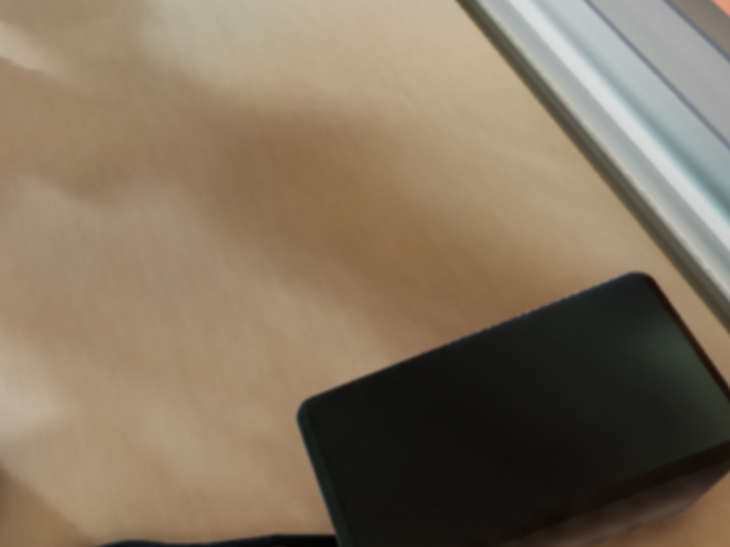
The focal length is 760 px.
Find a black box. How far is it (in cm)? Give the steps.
Location: (598, 441)
Edge pixels: (330, 519), (716, 368)
Apparent size = √((716 - 330)² + (519 - 368)²) = 414 px
Actual size ≈ 14.0 cm
Distance from the camera = focal length · actual size / apparent size = 760 · 14.0 / 414 = 25.7 cm
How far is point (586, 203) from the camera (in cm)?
40.9
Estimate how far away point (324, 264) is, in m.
0.43
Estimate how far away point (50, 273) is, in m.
0.48
